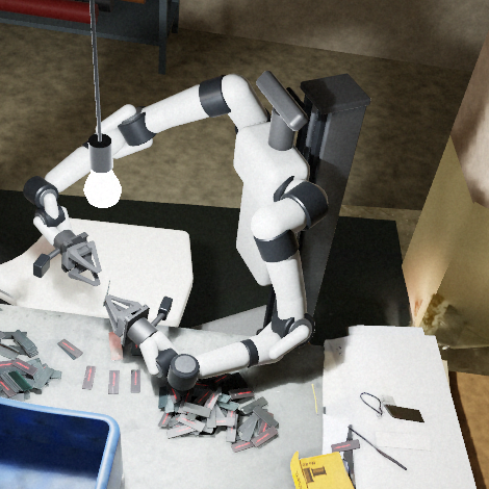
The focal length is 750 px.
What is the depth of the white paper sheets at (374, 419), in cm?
184.1
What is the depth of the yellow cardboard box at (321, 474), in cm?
167.0
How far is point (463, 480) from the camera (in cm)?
166.4
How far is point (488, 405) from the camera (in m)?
1.843
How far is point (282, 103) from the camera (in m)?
1.617
